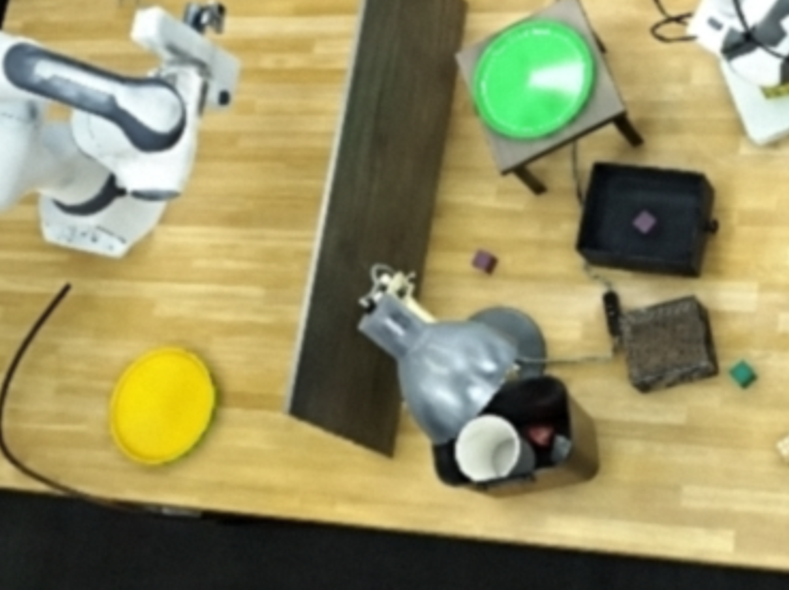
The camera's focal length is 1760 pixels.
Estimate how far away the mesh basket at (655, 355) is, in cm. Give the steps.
Real size ≈ 12.1 cm
Opposite edges: (626, 355), (711, 333)
Size in pixels = sqrt((711 - 626)^2 + (355 - 333)^2) = 88 px
Depth = focal length * real size / size in pixels = 1760 * 12.1 / 88 = 242.0 cm
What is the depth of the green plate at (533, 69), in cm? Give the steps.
Real size ≈ 17.3 cm
Opposite edges: (474, 79), (592, 79)
Size in pixels = 592 - 474 = 118 px
Depth = focal length * real size / size in pixels = 1760 * 17.3 / 118 = 258.0 cm
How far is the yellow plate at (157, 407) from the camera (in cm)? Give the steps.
Real size ≈ 17.4 cm
Opposite edges: (119, 447), (203, 364)
Size in pixels = sqrt((203 - 119)^2 + (447 - 364)^2) = 118 px
Depth = focal length * real size / size in pixels = 1760 * 17.4 / 118 = 259.5 cm
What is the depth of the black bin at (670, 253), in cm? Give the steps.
Real size ≈ 19.2 cm
Opposite edges: (581, 212), (717, 227)
Size in pixels = sqrt((717 - 581)^2 + (227 - 212)^2) = 137 px
Depth = focal length * real size / size in pixels = 1760 * 19.2 / 137 = 246.7 cm
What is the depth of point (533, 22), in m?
2.481
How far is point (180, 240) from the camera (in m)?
2.740
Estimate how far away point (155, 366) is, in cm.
266.2
